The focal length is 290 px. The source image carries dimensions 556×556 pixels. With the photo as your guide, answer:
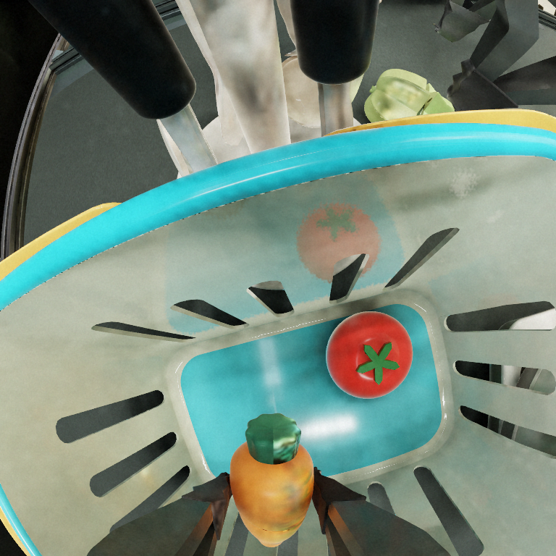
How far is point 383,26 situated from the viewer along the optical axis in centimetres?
18.6

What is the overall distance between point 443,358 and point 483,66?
15.8 centimetres

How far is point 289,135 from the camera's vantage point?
12.2 centimetres

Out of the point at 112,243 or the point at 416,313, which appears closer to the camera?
the point at 112,243

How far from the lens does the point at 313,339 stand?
165 millimetres

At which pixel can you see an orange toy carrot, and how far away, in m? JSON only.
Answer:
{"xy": [259, 462], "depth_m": 0.090}

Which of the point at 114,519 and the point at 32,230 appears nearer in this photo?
the point at 114,519

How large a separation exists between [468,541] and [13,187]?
0.546m

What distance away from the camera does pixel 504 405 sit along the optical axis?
10.4cm

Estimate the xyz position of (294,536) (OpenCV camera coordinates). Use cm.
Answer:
(1.2, 19.6, 15.4)

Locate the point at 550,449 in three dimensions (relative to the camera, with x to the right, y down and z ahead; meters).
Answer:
(0.134, 0.084, 0.076)

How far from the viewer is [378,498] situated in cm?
15.2

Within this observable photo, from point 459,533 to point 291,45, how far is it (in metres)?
0.443

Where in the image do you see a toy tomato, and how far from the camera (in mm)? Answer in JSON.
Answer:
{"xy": [361, 356], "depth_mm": 125}

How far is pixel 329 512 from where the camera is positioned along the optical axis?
0.261ft

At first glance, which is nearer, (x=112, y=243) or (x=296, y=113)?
(x=112, y=243)

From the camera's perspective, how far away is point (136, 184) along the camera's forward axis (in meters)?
0.192

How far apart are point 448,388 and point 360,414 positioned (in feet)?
0.195

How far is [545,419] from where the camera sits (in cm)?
7.6
